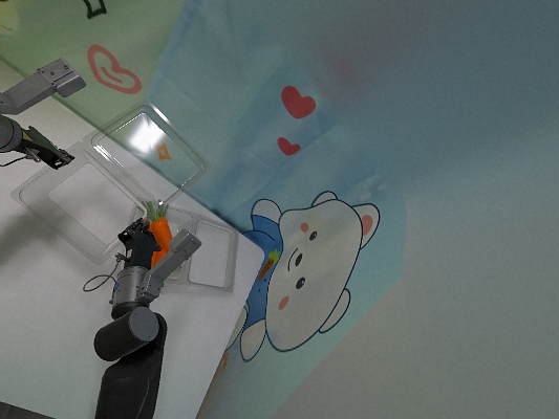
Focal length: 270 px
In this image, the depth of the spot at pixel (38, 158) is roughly 48 centimeters.
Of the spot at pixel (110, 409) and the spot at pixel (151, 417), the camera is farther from the spot at pixel (151, 417).
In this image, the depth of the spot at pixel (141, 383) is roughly 44 centimeters.
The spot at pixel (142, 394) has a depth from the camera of 44 centimeters.
